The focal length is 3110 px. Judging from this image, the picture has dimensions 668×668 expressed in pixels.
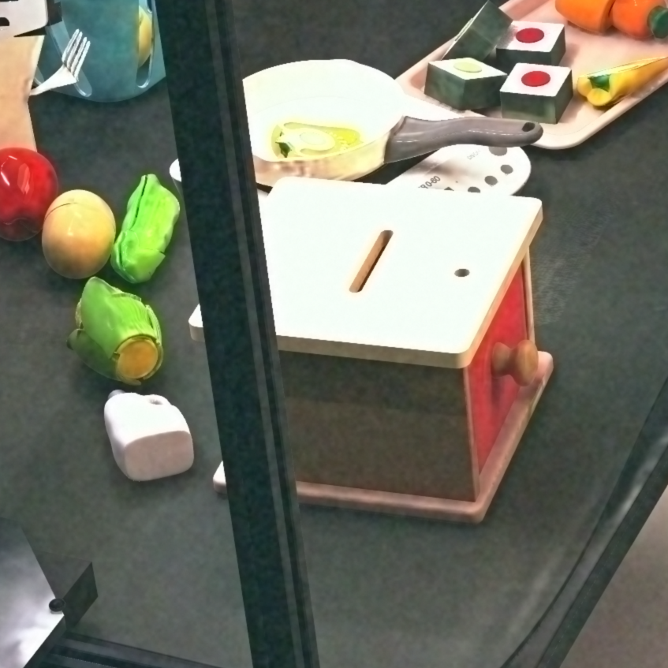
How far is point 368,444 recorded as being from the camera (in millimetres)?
1618

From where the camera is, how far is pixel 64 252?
1.83 m

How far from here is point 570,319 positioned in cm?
176.9

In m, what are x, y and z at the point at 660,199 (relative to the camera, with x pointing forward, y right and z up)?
(1.866, 0.196, 0.081)

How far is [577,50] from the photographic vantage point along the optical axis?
2.02 metres

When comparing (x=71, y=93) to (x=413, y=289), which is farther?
(x=71, y=93)

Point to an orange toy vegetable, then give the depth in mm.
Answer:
(652, 17), 2003 mm

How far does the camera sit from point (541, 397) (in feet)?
5.61

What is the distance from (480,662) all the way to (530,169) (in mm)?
430

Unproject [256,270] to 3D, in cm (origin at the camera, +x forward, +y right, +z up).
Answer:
(112.4, -2.8, 2.3)

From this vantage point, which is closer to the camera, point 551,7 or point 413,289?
point 413,289

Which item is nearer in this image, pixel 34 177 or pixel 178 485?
pixel 178 485

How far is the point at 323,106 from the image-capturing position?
6.290 ft

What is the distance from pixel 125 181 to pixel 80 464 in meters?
0.30

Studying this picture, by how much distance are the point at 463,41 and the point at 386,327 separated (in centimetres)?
44.8

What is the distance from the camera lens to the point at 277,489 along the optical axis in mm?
1169

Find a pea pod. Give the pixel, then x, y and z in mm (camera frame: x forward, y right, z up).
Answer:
(139, 263), at (1825, -114, 42)

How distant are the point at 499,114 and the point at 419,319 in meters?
0.41

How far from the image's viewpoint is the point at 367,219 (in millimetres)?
1668
